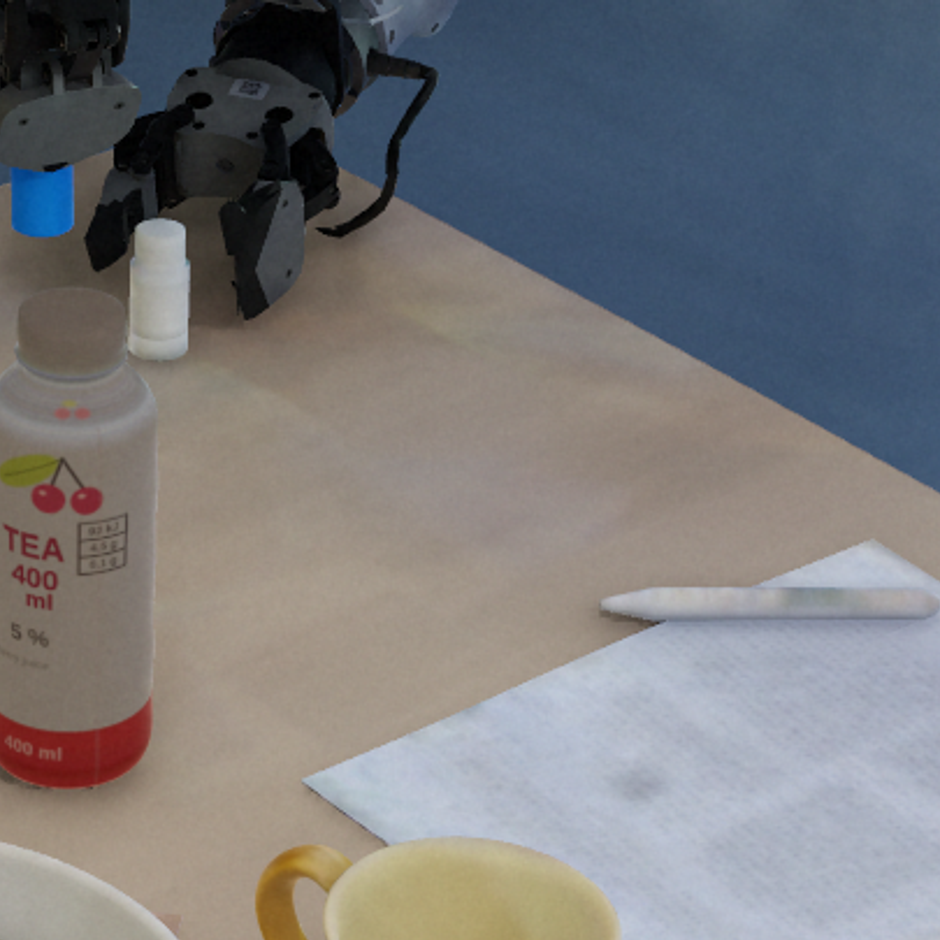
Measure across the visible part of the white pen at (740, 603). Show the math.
Actual size ~ 13.7 cm
Edge pixels: (598, 603), (939, 603)
Size in pixels = 939 - 598 = 341 px
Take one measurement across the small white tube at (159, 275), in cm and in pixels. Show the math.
Actual size ~ 6.3 cm
Edge pixels: (157, 359), (161, 218)
Size in pixels = sqrt((161 - 157)**2 + (359 - 218)**2) = 141 px
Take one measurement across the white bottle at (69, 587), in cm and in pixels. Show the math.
Actual size ~ 18.8 cm
Edge pixels: (69, 288), (69, 789)
Size in pixels = 789 - 288 = 501 px
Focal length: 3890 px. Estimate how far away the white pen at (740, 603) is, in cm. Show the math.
Distance from the camera = focal length * actual size / size in pixels = 3890 * 13.7 / 341 = 156.3 cm
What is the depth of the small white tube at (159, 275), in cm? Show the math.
Distance from the camera = focal length * actual size / size in pixels = 3890 * 6.3 / 141 = 173.8 cm
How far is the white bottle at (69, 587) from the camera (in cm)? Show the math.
Distance from the camera = focal length * actual size / size in pixels = 3890 * 18.8 / 501 = 146.0 cm
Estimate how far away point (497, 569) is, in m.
1.58
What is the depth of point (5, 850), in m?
1.22
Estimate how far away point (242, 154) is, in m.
1.76
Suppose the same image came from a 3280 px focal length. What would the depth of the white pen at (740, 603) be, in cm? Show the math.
Distance from the camera = focal length * actual size / size in pixels = 3280 * 13.7 / 341 = 131.8 cm
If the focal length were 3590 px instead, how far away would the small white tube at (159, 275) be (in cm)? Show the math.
Distance from the camera = focal length * actual size / size in pixels = 3590 * 6.3 / 141 = 160.4 cm
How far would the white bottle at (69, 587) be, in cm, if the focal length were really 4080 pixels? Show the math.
Distance from the camera = focal length * actual size / size in pixels = 4080 * 18.8 / 501 = 153.1 cm
